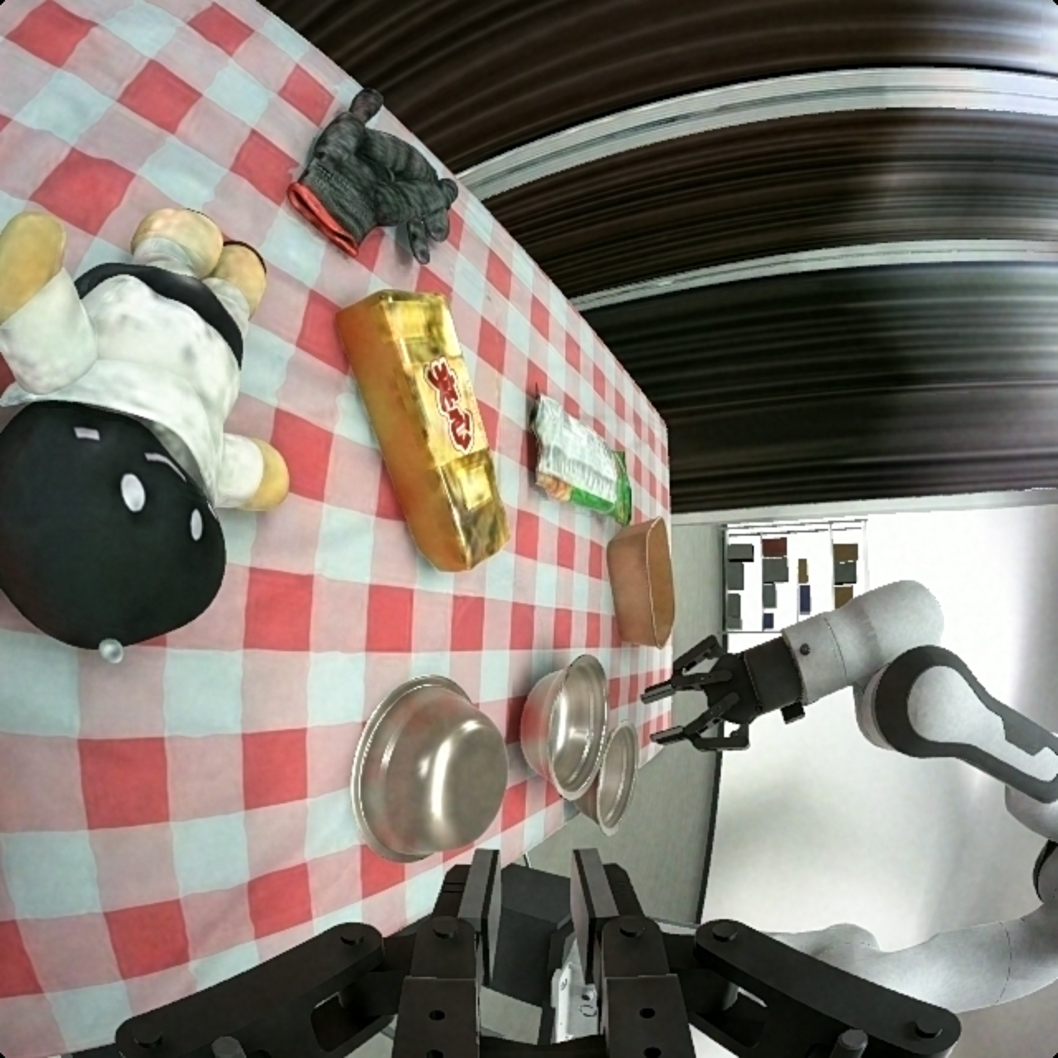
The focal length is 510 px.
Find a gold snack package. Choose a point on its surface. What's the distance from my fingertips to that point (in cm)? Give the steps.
Where the fingertips would meet: pixel (536, 888), depth ≈ 11.6 cm
Gold snack package: pixel (428, 381), depth ≈ 27.6 cm
Forward = object depth - fingertip depth = 27.6 - 11.6 = 16.0 cm
Right of the fingertips ≈ -5.8 cm
Down from the fingertips ≈ -18.1 cm
Total distance = sqrt(forward^2 + right^2 + down^2) = sqrt(16.0^2 + (-5.8)^2 + (-18.1)^2) = 24.8 cm
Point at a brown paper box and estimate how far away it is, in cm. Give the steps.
Pixel: (652, 622)
Edge pixels: (634, 524), (649, 646)
Span in pixels = sqrt((649 - 634)^2 + (646 - 524)^2) = 123 px
Real span ≈ 15.6 cm
Depth = focal length * real span / span in pixels = 510 * 15.6 / 123 = 64.7 cm
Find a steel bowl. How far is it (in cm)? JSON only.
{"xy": [559, 714], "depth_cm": 48.3}
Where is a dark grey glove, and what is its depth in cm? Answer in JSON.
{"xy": [392, 177], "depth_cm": 28.2}
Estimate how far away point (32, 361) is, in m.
0.083
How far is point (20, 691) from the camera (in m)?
0.115
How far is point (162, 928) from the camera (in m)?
0.139
